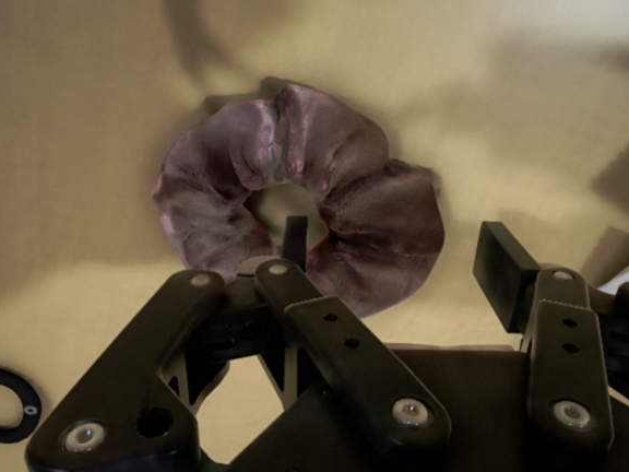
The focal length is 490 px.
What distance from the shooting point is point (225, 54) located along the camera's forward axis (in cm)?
16.1

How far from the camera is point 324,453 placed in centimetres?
7.5

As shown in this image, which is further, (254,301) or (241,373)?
(241,373)

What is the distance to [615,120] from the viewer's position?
0.17 metres

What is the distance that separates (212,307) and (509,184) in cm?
12.9

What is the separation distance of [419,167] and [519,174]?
39 mm

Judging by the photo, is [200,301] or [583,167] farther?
[583,167]

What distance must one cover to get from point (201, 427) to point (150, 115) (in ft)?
0.57

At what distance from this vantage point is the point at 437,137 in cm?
17.6

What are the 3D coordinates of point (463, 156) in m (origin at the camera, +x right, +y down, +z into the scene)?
(0.056, -0.030, 0.181)

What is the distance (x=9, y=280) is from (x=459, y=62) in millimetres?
200

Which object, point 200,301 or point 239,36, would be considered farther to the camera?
point 239,36

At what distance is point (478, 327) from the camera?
227mm

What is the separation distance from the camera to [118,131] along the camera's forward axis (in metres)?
0.17

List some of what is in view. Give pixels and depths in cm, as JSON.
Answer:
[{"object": "mauve scrunchie", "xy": [337, 157], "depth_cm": 16.2}]

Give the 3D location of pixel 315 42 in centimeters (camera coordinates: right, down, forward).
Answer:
(0.0, -6.3, 15.9)

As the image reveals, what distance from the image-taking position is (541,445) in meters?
0.07

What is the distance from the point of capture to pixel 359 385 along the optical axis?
80 mm
